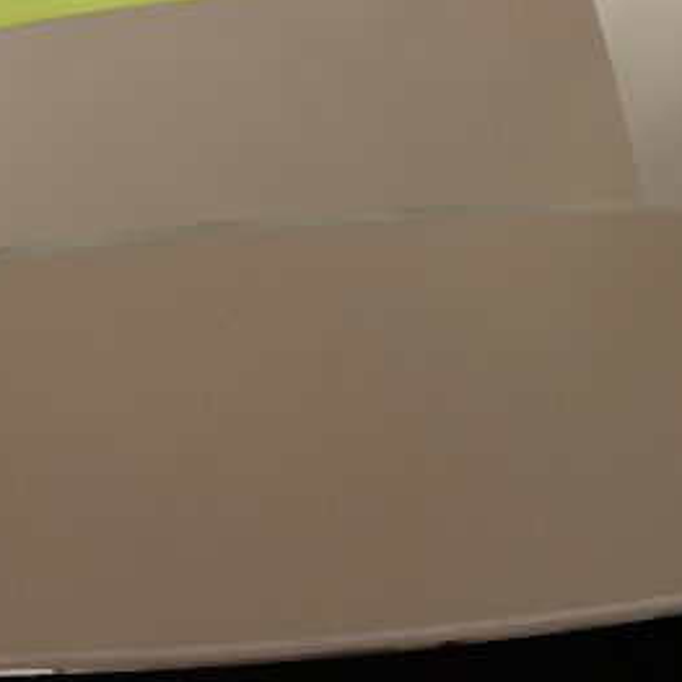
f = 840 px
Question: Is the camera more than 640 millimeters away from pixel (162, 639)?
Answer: no

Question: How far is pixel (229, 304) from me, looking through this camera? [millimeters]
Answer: Looks like 329 millimeters.

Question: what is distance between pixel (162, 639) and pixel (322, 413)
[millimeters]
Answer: Looks like 110 millimeters.

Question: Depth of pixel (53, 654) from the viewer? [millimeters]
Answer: 304 millimeters, roughly.

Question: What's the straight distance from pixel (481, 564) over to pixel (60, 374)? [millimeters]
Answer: approx 185 millimeters

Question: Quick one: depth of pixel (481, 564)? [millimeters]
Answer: Estimated at 326 millimeters.

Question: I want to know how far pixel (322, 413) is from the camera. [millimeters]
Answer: That's 327 millimeters.

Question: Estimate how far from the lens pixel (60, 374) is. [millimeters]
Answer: Roughly 320 millimeters.

